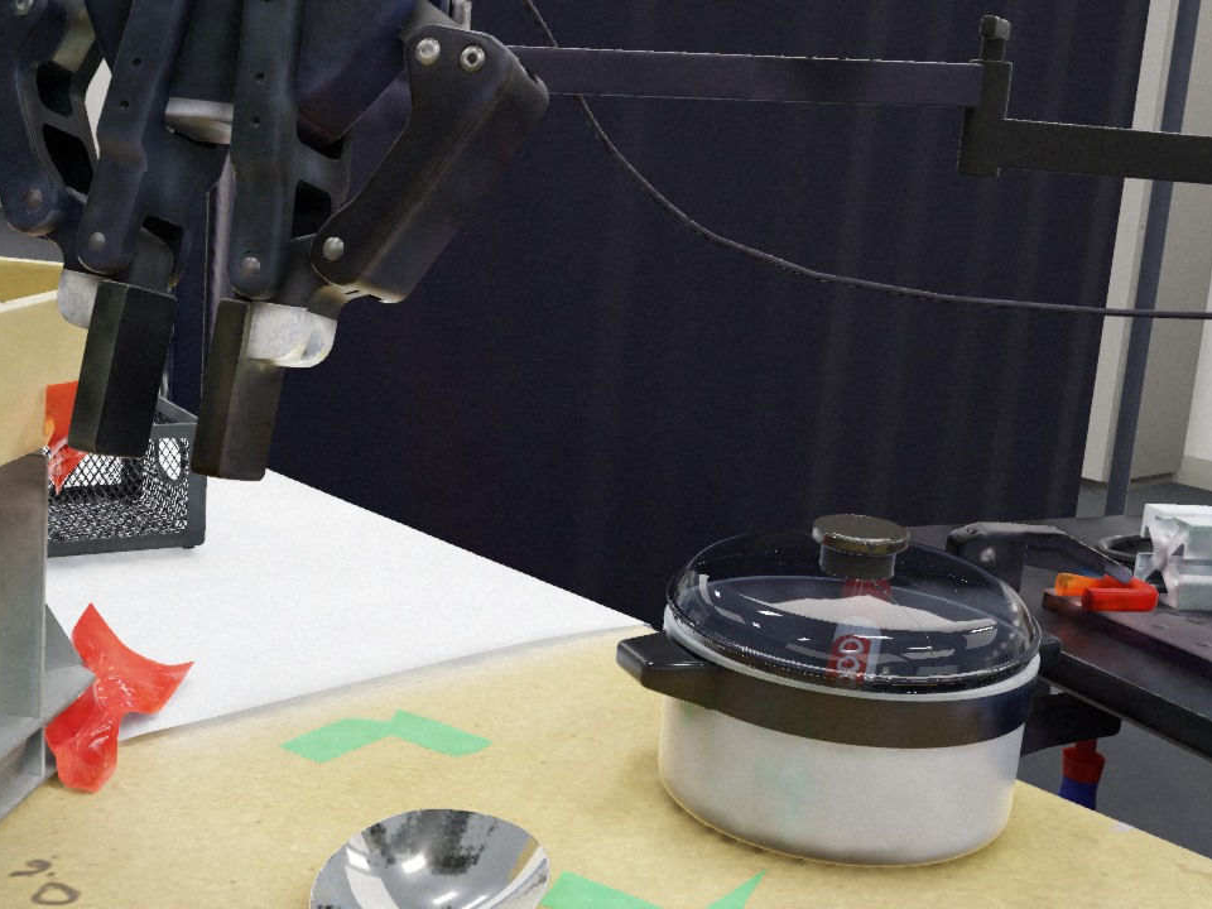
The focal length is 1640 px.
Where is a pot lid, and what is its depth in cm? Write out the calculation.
Location: (867, 594)
Endpoints: (677, 573), (1041, 633)
Size in the image = sqrt((1041 - 677)^2 + (633 - 573)^2) = 369 px
True size ≈ 11.8 cm
Distance = focal length * true size / size in the image = 1640 * 11.8 / 369 = 52.4 cm
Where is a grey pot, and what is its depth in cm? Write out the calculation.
Location: (936, 801)
Endpoints: (660, 728), (1019, 753)
Size in the image = sqrt((1019 - 660)^2 + (753 - 728)^2) = 360 px
True size ≈ 11.6 cm
Distance = focal length * true size / size in the image = 1640 * 11.6 / 360 = 52.8 cm
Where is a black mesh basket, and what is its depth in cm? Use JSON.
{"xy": [193, 506], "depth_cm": 78.0}
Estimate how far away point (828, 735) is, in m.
0.495
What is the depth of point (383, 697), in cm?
62.1
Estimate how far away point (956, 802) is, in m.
0.508
